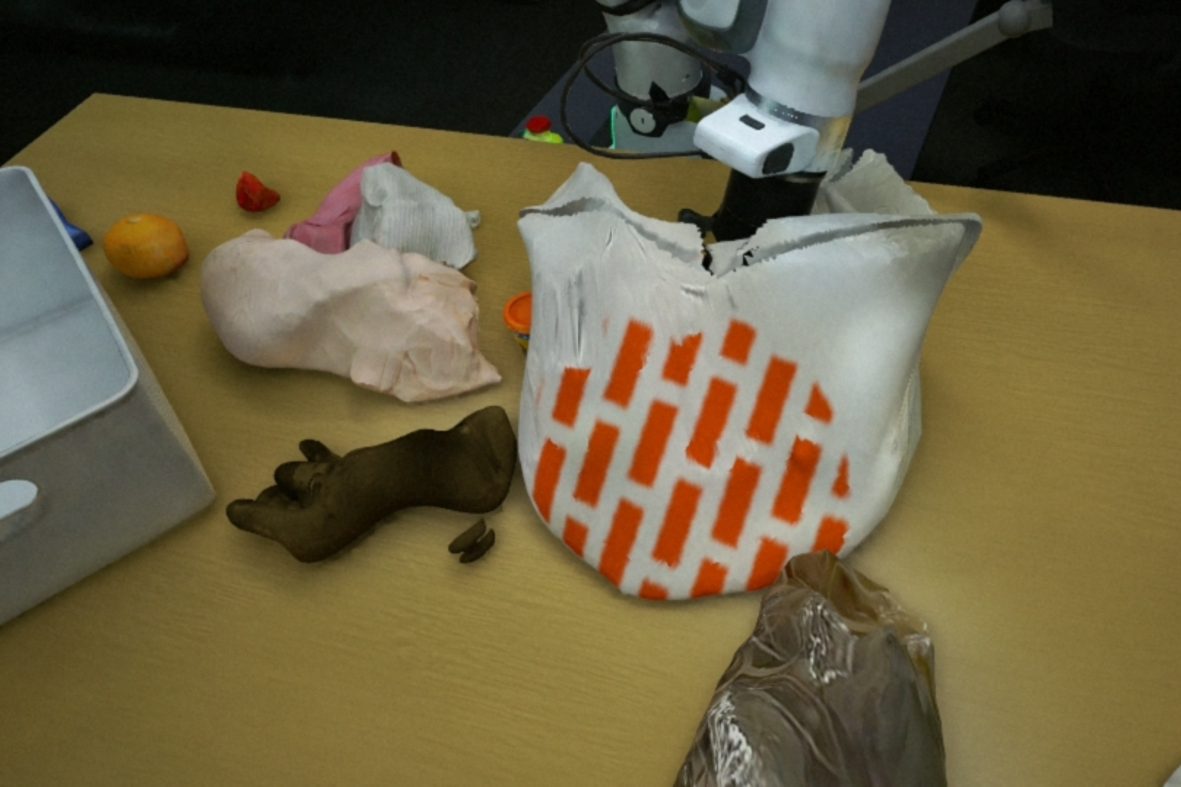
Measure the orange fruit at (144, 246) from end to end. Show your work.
Real size ≈ 6.9 cm
Opposite edges: (134, 214), (155, 277)
Size in the image = √((155 - 134)² + (277 - 214)²) = 66 px
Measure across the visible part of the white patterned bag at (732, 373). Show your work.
Real size ≈ 31.3 cm
Opposite edges: (524, 375), (919, 372)
Size in the image = √((919 - 524)² + (375 - 372)²) = 395 px
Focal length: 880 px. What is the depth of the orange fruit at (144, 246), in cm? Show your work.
Distance = focal length · real size / size in the image = 880 · 6.9 / 66 = 92.0 cm
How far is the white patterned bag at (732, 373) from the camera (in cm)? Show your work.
Distance = focal length · real size / size in the image = 880 · 31.3 / 395 = 69.7 cm
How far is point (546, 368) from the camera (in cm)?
69.7
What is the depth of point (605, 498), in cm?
68.1
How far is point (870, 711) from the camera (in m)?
0.53
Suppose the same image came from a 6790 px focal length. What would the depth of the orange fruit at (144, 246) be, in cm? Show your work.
Distance = focal length · real size / size in the image = 6790 · 6.9 / 66 = 709.9 cm
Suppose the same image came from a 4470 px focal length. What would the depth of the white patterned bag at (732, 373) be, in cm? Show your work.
Distance = focal length · real size / size in the image = 4470 · 31.3 / 395 = 354.2 cm
